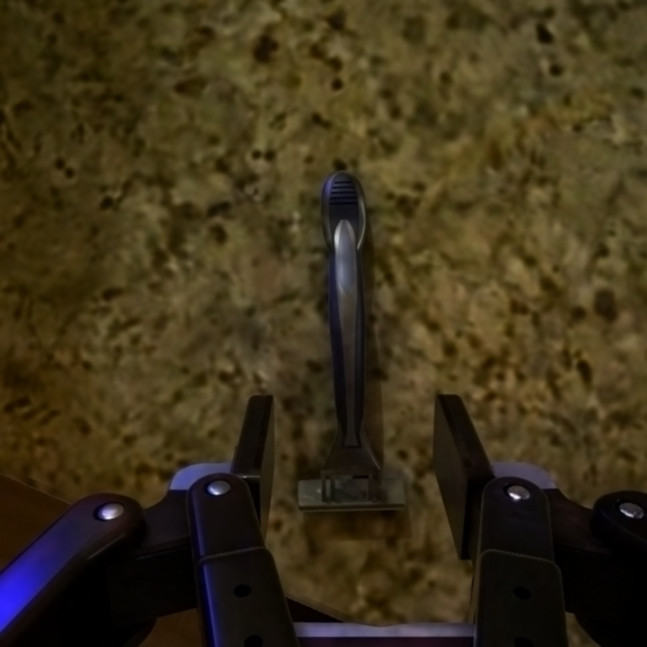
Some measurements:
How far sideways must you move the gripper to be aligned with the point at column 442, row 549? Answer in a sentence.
Taken left-right from the claw, the point at column 442, row 549 is located 3.7 centimetres right.
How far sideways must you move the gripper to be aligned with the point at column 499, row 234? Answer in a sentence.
Taken left-right from the claw, the point at column 499, row 234 is located 6.0 centimetres right.
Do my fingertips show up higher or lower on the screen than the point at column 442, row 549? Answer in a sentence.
The fingertips are higher in the camera image.
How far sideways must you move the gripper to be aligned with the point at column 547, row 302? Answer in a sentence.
Taken left-right from the claw, the point at column 547, row 302 is located 7.8 centimetres right.
